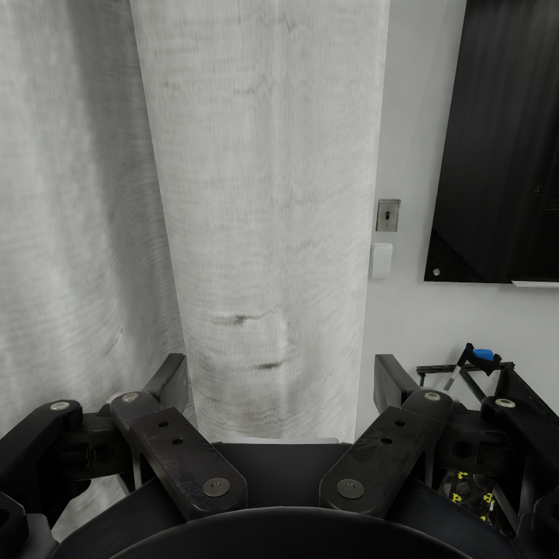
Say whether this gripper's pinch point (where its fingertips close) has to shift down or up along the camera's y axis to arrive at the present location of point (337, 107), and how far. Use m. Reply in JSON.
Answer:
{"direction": "up", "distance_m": 0.103}

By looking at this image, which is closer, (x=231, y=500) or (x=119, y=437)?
(x=231, y=500)

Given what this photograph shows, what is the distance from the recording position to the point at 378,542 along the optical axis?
4.2 centimetres

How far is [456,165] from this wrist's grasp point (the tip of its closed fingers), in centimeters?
123.4

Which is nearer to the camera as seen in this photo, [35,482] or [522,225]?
[35,482]

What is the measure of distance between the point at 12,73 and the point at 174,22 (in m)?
0.05

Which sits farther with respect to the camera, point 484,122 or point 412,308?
point 412,308

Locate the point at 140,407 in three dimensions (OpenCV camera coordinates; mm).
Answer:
(-41, 38, 118)

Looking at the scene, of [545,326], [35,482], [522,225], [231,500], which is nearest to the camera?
[231,500]

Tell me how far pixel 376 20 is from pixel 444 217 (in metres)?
1.24

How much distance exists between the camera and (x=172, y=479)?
0.08 m

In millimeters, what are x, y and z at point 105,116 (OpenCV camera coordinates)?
(-85, -80, 198)

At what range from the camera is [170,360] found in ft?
0.52

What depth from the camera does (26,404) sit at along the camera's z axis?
0.14 m

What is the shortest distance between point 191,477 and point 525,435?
82mm

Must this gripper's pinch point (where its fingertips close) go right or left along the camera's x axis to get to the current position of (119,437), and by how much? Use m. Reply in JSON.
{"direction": "left", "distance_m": 0.048}

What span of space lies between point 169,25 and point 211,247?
0.07 meters

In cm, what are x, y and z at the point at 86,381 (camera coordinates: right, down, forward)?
(-7.2, 3.8, 15.2)

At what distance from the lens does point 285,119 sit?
136 mm

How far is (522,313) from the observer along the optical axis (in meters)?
1.46

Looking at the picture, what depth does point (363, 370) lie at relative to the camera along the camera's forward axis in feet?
5.33

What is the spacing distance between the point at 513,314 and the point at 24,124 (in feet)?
5.40

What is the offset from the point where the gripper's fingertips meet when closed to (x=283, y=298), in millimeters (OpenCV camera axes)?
(1, -31, -15)

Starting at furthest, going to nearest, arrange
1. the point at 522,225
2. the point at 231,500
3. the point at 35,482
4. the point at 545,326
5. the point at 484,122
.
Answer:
the point at 545,326 → the point at 522,225 → the point at 484,122 → the point at 35,482 → the point at 231,500

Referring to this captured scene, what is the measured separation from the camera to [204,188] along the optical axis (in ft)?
0.46

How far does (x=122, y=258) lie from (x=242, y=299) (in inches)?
3.00

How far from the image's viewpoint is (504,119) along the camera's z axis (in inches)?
45.70
